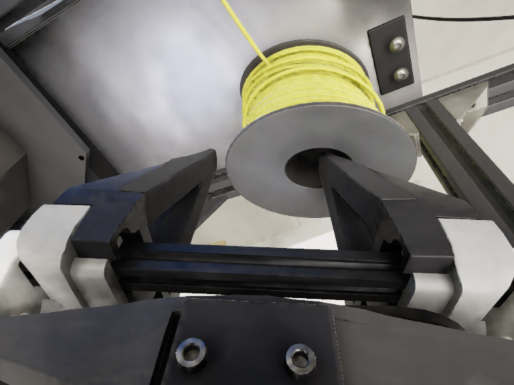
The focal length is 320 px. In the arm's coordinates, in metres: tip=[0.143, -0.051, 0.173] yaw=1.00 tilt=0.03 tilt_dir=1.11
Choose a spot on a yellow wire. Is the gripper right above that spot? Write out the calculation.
Yellow wire: at (260, 54)
Spot straight below the gripper: (268, 88)
Gap right in the picture ≈ -0.006 m
Gap up in the picture ≈ 0.030 m
Picture right, in the arm's axes = (cos(yaw), sin(yaw)) = (cos(1.00), sin(1.00)) = (0.540, 0.841)
Picture up, in the arm's axes = (-sin(yaw), cos(yaw)) = (-0.841, 0.540)
Move = gap right × picture right + gap up × picture up = -0.006 × (0.540, 0.841) + 0.030 × (-0.841, 0.540) = (-0.028, 0.011) m
Goal = tip + move = (0.143, -0.051) + (-0.028, 0.011) = (0.115, -0.040) m
Length of the move = √((-0.028)² + 0.011²) = 0.030 m
Lined up (within 0.02 m)? 0.030 ≥ 0.02, so no
